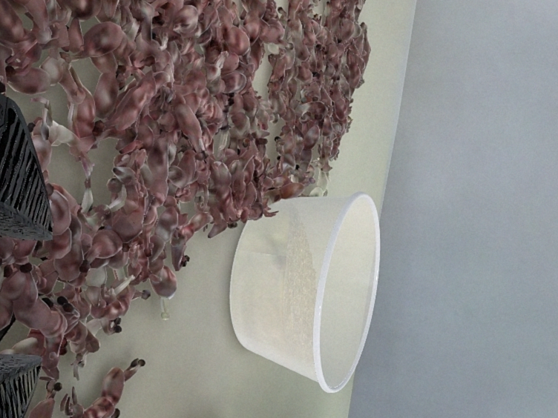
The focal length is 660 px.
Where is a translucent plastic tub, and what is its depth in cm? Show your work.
Position in the image: (300, 313)
Edge pixels: (291, 369), (316, 196)
Size in pixels = sqrt((316 - 291)**2 + (369 - 196)**2) = 175 px
True size ~ 12.1 cm
Distance from the camera = focal length * true size / size in pixels = 660 * 12.1 / 175 = 45.6 cm
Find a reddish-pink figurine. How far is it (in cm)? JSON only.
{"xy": [187, 165], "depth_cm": 35.0}
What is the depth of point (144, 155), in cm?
31.1
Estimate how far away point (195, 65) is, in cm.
34.5
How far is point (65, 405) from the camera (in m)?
0.30
